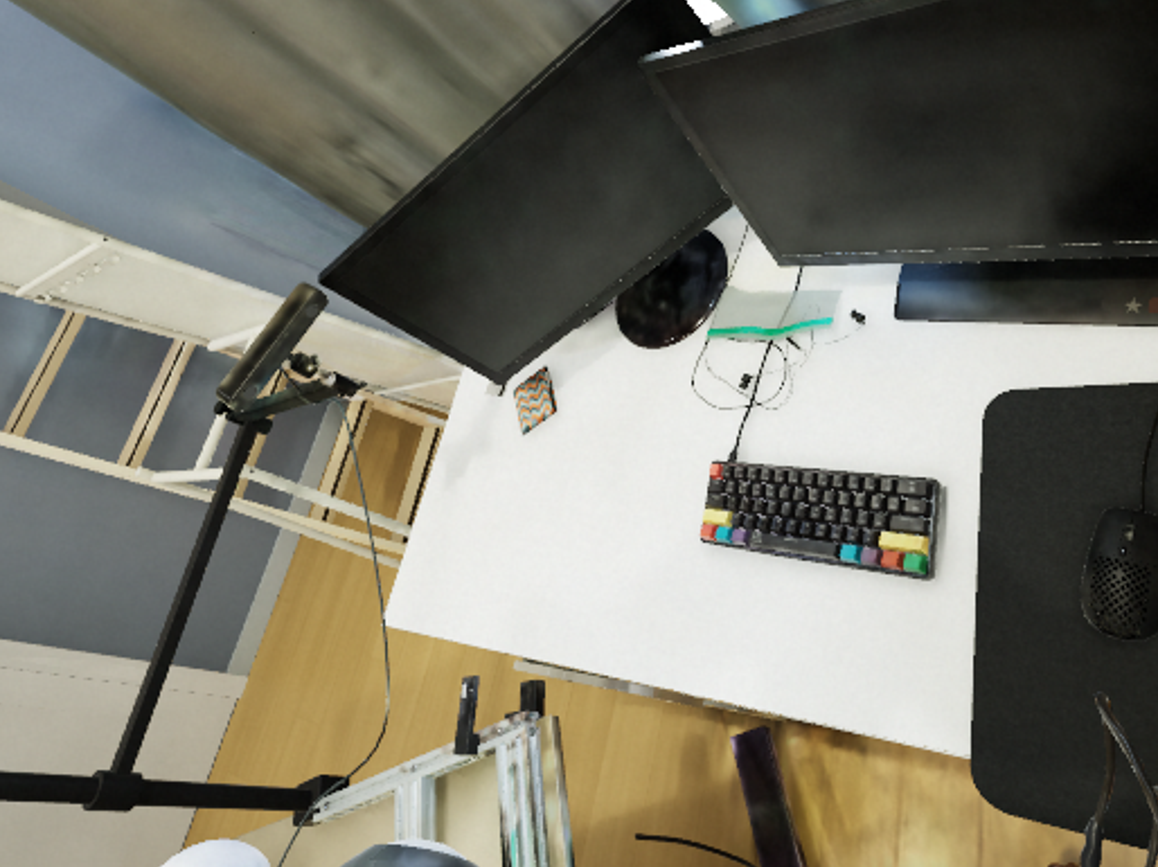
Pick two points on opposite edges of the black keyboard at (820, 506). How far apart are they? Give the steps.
Actual size ≈ 10.6 cm
Edge pixels: (816, 562), (824, 468)
Apparent size = √((824 − 816)² + (562 − 468)²) = 94 px
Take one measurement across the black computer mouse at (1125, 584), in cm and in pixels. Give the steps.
Actual size ≈ 11.6 cm
Edge pixels: (1120, 639), (1132, 509)
Apparent size = √((1132 − 1120)² + (639 − 509)²) = 131 px
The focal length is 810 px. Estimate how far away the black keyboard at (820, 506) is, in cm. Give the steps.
Depth = focal length × actual size ÷ apparent size = 810 × 10.6 ÷ 94 = 91.3 cm
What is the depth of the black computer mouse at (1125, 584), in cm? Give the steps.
Depth = focal length × actual size ÷ apparent size = 810 × 11.6 ÷ 131 = 71.7 cm
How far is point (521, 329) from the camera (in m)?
1.186
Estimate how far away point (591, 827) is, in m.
1.770
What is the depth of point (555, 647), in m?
1.106
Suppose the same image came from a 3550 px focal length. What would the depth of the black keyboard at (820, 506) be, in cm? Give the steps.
Depth = focal length × actual size ÷ apparent size = 3550 × 10.6 ÷ 94 = 400.3 cm
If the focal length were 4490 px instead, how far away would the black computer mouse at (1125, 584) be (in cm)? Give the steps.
Depth = focal length × actual size ÷ apparent size = 4490 × 11.6 ÷ 131 = 397.6 cm
